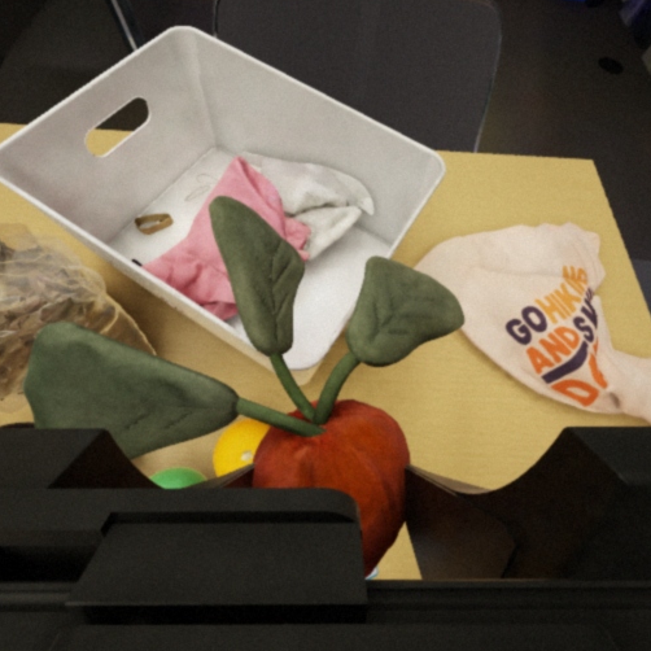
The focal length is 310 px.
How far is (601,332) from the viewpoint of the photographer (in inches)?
16.40

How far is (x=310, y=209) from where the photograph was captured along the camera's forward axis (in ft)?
1.52

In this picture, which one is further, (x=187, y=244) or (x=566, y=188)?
(x=566, y=188)

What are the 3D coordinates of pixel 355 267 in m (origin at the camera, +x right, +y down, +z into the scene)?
(0.046, -0.087, 0.464)

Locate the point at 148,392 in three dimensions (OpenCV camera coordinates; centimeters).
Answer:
(-7.0, 2.6, 12.0)

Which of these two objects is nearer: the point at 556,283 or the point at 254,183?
the point at 254,183

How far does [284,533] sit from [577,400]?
0.50 m

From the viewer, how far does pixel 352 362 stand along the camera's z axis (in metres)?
0.14

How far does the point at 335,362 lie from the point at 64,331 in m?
0.33

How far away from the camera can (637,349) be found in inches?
17.87

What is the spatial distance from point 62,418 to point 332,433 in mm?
106

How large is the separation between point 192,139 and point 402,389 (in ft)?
1.62

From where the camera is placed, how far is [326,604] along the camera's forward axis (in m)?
0.03

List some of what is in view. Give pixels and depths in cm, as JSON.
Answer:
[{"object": "red plush radish", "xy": [95, 380], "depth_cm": 11.4}, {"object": "pale pink shirt", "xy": [525, 278], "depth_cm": 42.1}, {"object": "brown rubber band", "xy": [151, 217], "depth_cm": 45.7}]

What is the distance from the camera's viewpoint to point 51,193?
35.5 centimetres

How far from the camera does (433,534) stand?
0.334 feet

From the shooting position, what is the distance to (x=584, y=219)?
0.53 m

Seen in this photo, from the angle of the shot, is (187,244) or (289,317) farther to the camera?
(187,244)
